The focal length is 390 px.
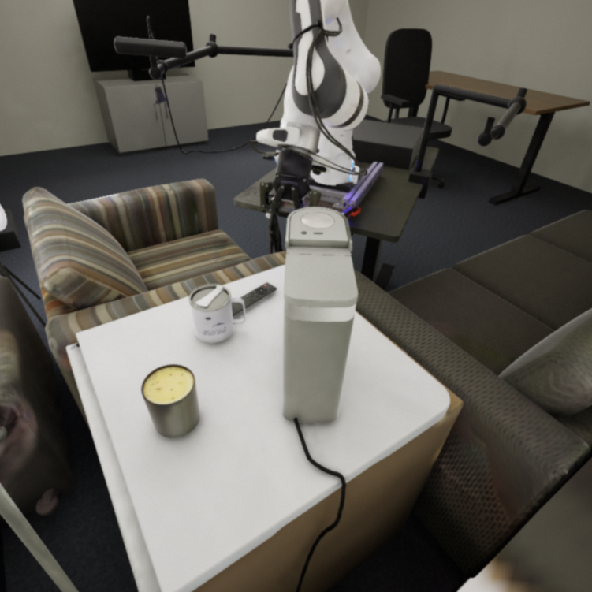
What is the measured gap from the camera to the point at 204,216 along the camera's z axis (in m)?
1.778

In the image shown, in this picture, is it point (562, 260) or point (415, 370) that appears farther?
point (562, 260)

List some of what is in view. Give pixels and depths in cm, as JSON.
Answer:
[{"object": "black power cord", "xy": [299, 430], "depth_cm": 69.1}, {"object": "white mug", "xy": [212, 325], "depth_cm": 85.1}, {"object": "candle jar", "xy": [165, 385], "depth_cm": 67.1}, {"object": "gray coffee maker", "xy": [318, 267], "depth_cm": 61.7}, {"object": "black remote control", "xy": [267, 290], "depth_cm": 102.5}]

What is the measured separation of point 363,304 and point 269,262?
0.334 meters

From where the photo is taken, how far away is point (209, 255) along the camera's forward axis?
5.342 ft

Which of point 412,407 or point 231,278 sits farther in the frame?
point 231,278

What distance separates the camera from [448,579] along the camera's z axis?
111.9 centimetres

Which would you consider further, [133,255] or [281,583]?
[133,255]

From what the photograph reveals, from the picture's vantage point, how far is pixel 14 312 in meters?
1.308

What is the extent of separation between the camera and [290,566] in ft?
2.517

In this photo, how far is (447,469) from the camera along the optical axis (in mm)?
996

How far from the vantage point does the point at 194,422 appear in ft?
2.304

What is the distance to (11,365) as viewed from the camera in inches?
42.69

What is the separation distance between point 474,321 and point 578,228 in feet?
3.499

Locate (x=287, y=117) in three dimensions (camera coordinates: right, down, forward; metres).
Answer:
(-0.018, -0.368, 0.811)

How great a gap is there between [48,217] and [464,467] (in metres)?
1.353

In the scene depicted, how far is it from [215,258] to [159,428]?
1.012 meters

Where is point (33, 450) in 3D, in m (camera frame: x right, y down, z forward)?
(-0.725, 0.426, 1.082)
